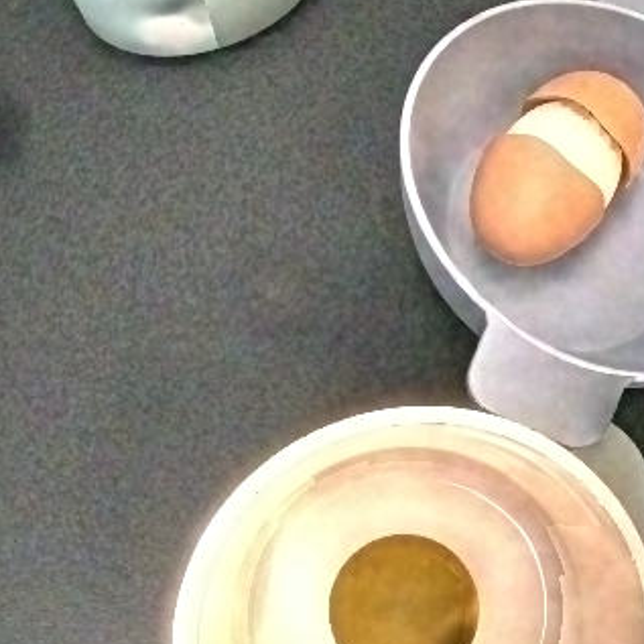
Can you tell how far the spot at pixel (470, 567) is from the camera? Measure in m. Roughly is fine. 0.19 m
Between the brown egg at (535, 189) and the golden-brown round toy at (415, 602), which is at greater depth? The brown egg
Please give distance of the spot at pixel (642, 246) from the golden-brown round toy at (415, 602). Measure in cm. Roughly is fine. 14 cm
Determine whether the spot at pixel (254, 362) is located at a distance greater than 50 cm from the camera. No
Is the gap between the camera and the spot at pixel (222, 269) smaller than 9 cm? No
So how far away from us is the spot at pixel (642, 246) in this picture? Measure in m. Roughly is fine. 0.21 m
